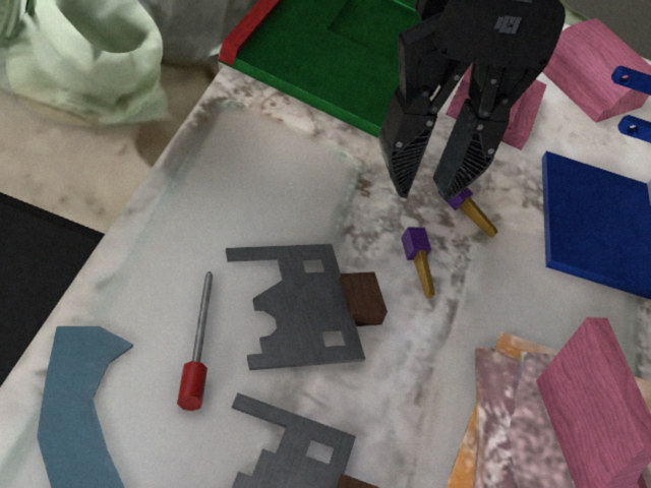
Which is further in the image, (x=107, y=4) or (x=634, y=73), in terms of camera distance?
(x=107, y=4)

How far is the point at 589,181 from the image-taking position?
79.0 cm

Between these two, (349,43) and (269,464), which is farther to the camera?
(349,43)

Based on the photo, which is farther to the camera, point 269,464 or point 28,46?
point 28,46

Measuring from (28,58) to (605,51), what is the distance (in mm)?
1207

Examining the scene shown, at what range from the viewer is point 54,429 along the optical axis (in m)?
0.51

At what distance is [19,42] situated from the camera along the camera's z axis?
1.78 metres

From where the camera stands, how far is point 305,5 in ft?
2.75

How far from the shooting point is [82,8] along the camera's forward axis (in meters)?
1.89

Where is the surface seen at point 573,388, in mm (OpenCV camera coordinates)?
(155, 91, 589)

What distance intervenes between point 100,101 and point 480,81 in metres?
1.26

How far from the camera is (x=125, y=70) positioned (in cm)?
168.8

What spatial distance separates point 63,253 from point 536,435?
84.1 centimetres

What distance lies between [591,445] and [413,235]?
0.19 metres

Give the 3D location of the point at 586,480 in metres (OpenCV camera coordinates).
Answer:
(0.158, 0.143, 0.571)

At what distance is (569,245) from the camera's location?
0.73 metres

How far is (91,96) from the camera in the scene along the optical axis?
1.74m
